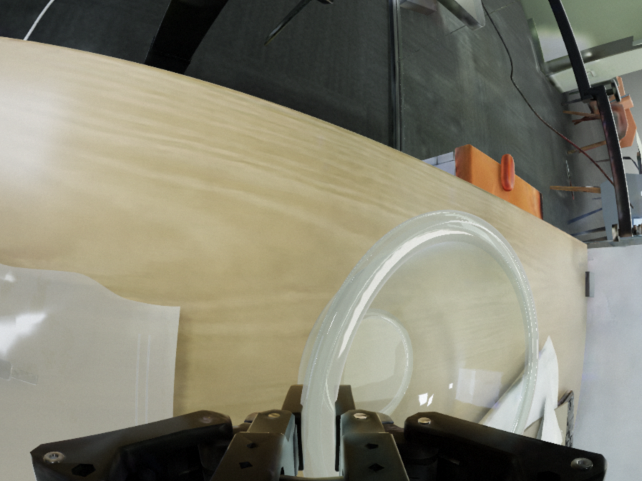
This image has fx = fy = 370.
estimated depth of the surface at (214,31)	93.5cm
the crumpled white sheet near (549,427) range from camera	34.1cm
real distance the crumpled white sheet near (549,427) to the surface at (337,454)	39.2cm
